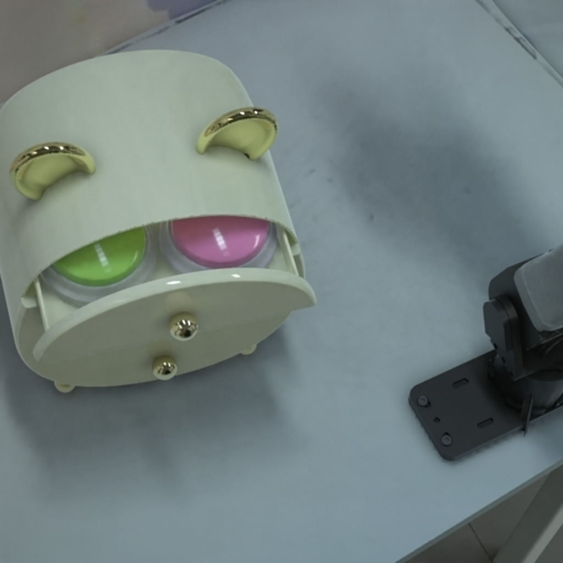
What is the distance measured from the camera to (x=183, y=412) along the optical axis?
127.0cm

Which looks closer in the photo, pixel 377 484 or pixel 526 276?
pixel 526 276

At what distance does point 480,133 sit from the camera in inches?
56.21

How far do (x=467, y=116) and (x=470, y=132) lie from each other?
0.018m

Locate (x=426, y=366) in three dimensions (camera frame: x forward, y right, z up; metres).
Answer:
(1.309, 0.123, -0.072)

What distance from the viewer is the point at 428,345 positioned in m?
1.319

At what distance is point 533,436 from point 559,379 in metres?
0.075

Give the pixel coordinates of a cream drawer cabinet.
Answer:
(140, 159)

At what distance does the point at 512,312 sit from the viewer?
118.8 centimetres

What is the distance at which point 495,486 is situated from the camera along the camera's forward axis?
126.2 centimetres

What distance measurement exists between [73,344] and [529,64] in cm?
60.5

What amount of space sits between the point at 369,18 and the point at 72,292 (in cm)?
51.9

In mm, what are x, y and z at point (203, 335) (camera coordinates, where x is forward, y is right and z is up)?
(1219, -62, -42)

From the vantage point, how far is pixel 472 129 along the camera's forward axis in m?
1.429

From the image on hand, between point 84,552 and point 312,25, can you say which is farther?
point 312,25

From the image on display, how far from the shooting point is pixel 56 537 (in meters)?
1.210

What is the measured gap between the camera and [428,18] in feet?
4.878

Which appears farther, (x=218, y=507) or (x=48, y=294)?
(x=218, y=507)
